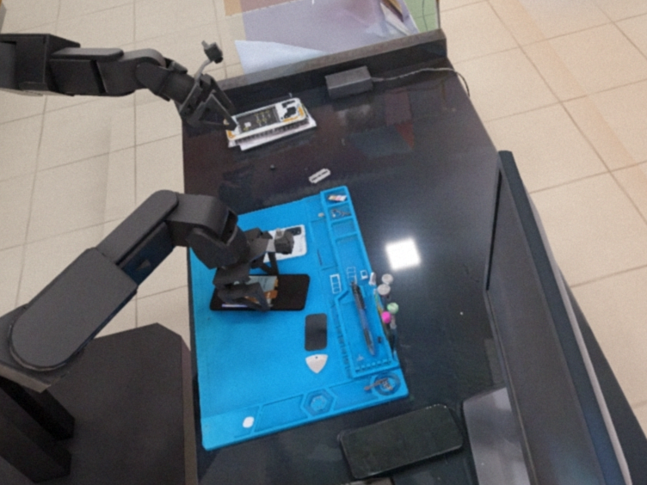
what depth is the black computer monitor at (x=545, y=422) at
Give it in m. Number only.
0.72

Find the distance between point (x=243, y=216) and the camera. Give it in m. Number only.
1.30

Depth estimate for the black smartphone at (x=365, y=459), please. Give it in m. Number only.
0.93

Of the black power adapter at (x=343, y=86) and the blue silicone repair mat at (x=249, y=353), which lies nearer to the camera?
blue silicone repair mat

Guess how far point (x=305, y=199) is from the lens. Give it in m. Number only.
1.29

